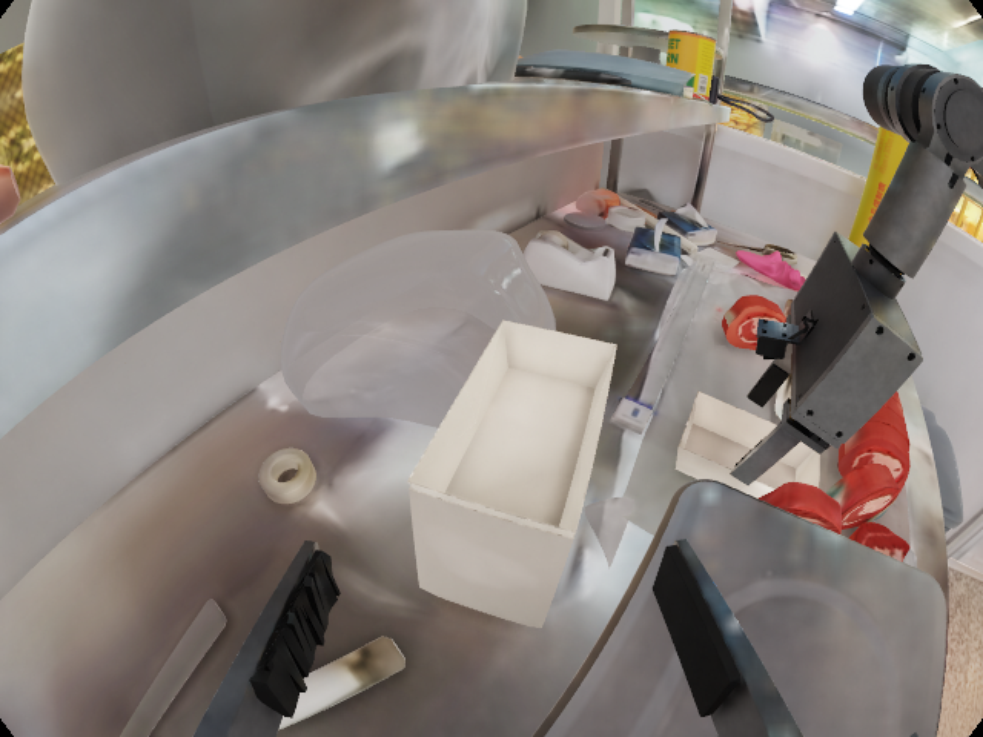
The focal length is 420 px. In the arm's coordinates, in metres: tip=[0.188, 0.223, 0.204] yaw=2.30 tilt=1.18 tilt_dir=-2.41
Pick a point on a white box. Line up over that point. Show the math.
White box: pixel (527, 389)
Where the gripper would land: (491, 668)
Gap right in the image ≈ 0.024 m
Gap up in the image ≈ 0.169 m
Image right, in the arm's axes = (cos(yaw), sin(yaw)) = (cos(2.30), sin(2.30)) = (-0.666, 0.746)
Image up, in the arm's axes = (-sin(yaw), cos(yaw)) = (-0.746, -0.666)
Move = gap right × image right + gap up × image up = 0.024 × (-0.666, 0.746) + 0.169 × (-0.746, -0.666) = (-0.142, -0.095) m
Target = tip + move = (0.188, 0.223) + (-0.142, -0.095) = (0.046, 0.128) m
Distance to move = √((-0.142)² + (-0.095)²) = 0.171 m
Lined up before moving (within 0.02 m)? 0.171 ≥ 0.02, so no
